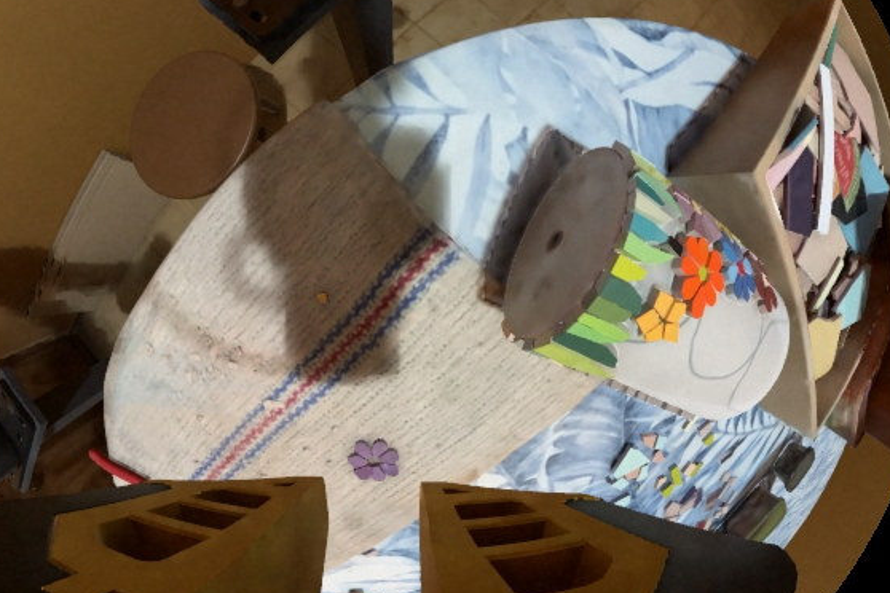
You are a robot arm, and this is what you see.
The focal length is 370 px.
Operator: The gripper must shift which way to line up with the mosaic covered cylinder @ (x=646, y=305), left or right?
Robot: right
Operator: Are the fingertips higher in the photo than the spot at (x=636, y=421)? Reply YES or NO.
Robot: NO
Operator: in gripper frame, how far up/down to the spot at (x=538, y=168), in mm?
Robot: up by 116mm
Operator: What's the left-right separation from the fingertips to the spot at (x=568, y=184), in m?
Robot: right by 0.094m
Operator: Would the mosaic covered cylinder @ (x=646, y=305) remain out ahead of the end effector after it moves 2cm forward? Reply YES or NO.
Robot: YES
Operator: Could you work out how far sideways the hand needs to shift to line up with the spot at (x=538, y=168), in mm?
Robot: right by 92mm
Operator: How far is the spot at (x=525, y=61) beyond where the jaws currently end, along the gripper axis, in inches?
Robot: 5.3in
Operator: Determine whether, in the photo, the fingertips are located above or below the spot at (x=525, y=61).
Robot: below
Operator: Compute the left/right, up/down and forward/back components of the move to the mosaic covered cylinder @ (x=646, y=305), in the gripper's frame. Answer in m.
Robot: right by 0.099m, up by 0.039m, forward by 0.049m
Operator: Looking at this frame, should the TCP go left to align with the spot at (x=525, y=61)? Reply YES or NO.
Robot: NO
